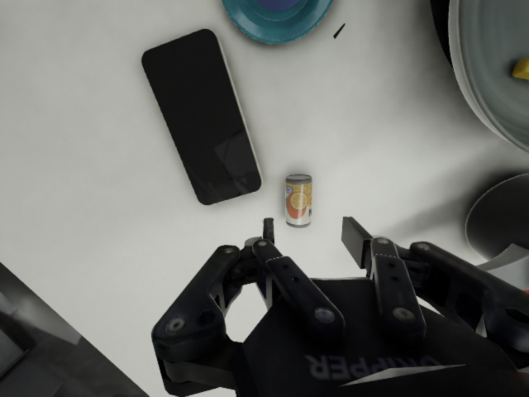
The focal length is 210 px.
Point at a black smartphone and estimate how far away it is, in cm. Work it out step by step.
Location: (190, 115)
Edges: (169, 133), (240, 105)
Size in the image = √((240 − 169)² + (133 − 105)²) = 76 px
Actual size ≈ 7.3 cm
Distance from the camera = focal length × actual size / size in the image = 210 × 7.3 / 76 = 20.2 cm
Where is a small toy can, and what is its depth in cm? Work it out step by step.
Location: (302, 198)
Edges: (298, 174), (298, 228)
Size in the image = 228 − 174 = 54 px
Actual size ≈ 5.5 cm
Distance from the camera = focal length × actual size / size in the image = 210 × 5.5 / 54 = 21.4 cm
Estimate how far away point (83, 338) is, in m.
1.297
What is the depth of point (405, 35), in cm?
18.7
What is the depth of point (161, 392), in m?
0.332
